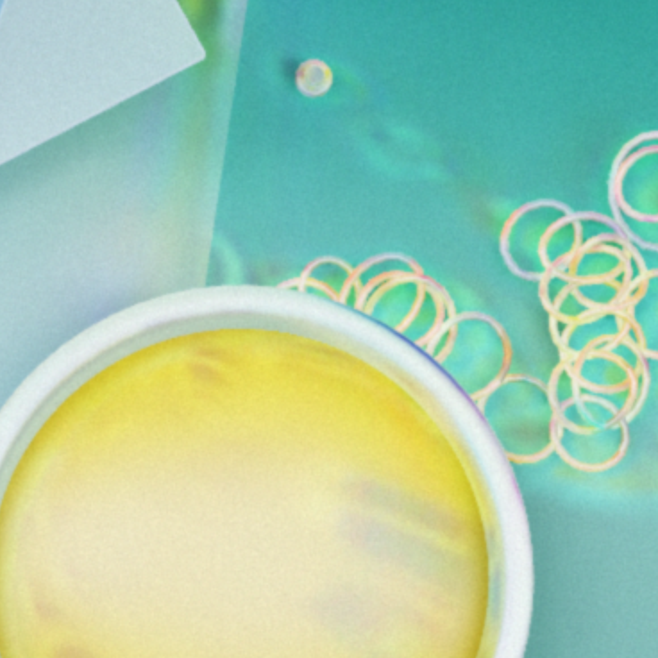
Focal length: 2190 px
1. How far from the camera would you say pixel (628, 303) is?
A. 0.814 m B. 1.193 m
A
2. Distance between pixel (379, 635) and pixel (458, 438) please
A. 0.117 m B. 0.046 m C. 0.073 m
C
3. depth from camera for pixel (458, 438)
A. 0.353 m B. 0.758 m
B
4. distance from camera to pixel (192, 379)?
A. 0.076 m B. 0.350 m C. 0.751 m D. 0.163 m
C
